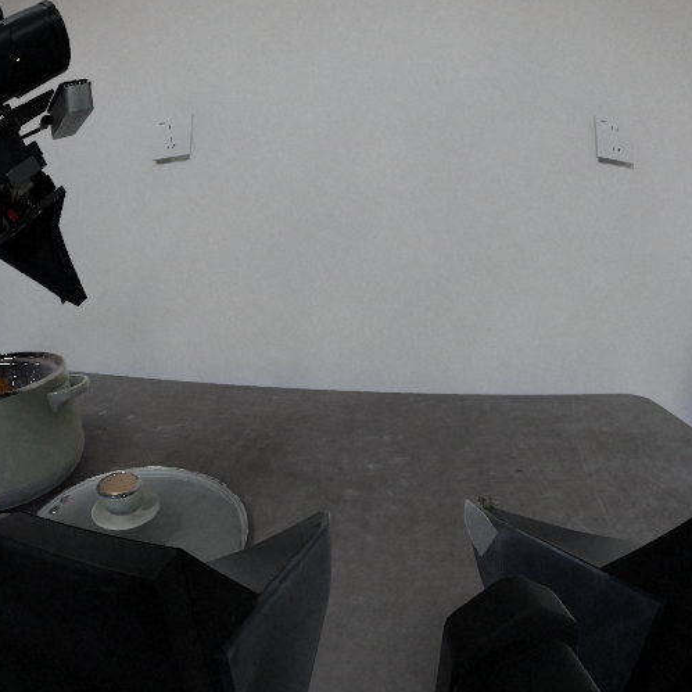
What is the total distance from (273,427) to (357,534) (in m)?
0.269

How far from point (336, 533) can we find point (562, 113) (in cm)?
77.2

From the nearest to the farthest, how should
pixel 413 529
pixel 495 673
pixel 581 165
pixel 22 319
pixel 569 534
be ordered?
1. pixel 495 673
2. pixel 569 534
3. pixel 413 529
4. pixel 581 165
5. pixel 22 319

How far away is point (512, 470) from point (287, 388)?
44.5cm

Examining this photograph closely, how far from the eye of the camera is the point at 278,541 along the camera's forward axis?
0.228ft

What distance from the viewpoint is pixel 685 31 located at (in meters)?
0.479

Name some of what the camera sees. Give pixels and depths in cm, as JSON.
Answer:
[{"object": "green pot", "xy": [10, 411], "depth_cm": 30.7}]

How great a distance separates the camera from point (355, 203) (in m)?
0.678

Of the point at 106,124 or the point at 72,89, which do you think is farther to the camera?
the point at 106,124

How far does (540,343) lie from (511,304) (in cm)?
9.6

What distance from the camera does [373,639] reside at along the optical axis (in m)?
0.232

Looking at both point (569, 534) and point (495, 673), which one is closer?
point (495, 673)

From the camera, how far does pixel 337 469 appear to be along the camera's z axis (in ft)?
1.557

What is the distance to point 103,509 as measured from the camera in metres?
0.308

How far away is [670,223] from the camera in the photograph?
0.605 meters

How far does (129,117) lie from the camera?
0.680m

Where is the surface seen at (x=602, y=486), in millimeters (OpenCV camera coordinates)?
(303, 169, 394)

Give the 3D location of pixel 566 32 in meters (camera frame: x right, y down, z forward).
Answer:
(0.428, -0.619, 0.543)
